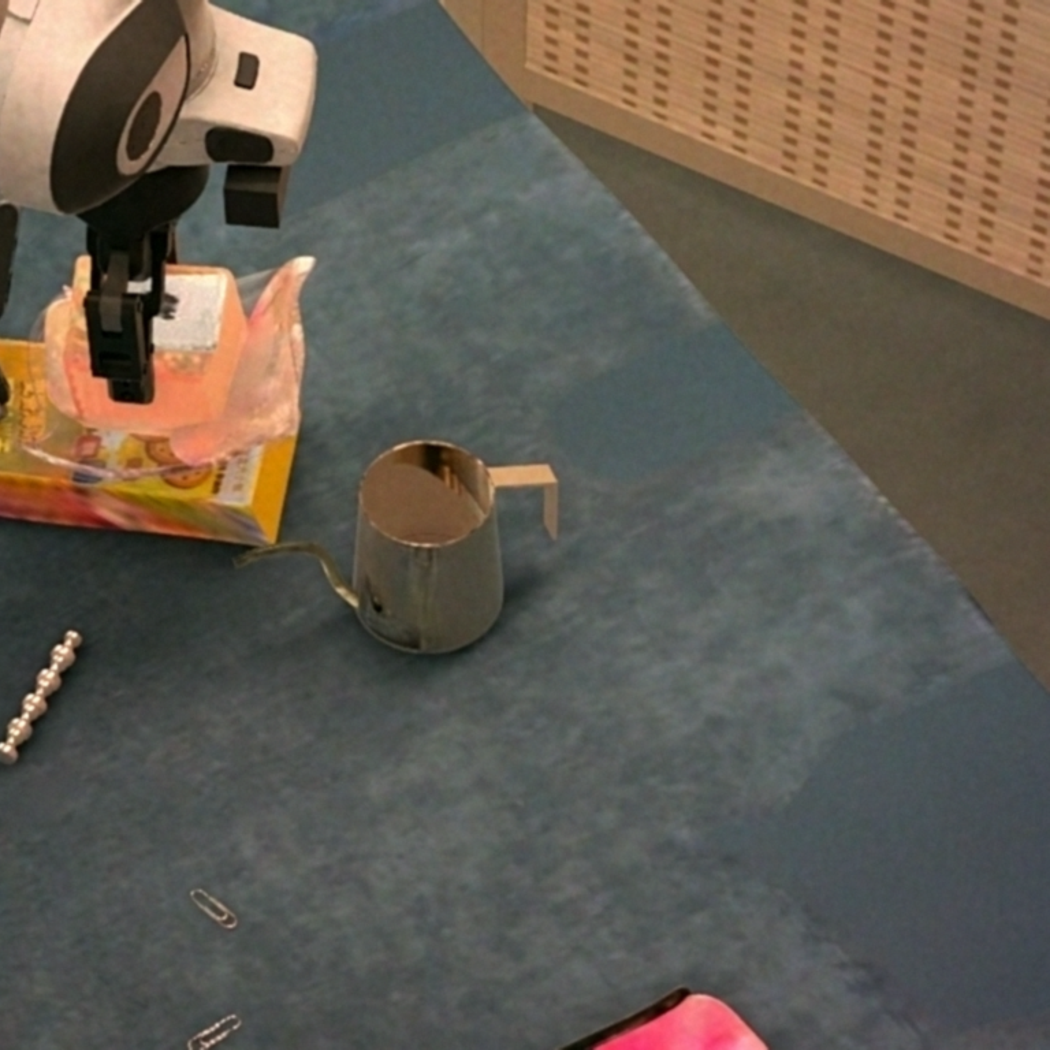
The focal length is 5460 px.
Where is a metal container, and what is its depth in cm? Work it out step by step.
Location: (438, 577)
Endpoints: (363, 475), (478, 638)
Size in the image = sqrt((478 - 363)^2 + (638 - 475)^2) = 199 px
Physical size: about 9.9 cm
Distance from the camera = focal length * physical size / size in the image = 5460 * 9.9 / 199 = 271.6 cm
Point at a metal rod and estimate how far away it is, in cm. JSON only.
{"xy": [51, 676], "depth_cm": 264.7}
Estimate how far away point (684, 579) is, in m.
2.692
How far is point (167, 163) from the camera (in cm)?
248.6
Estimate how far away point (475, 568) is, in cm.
263.1
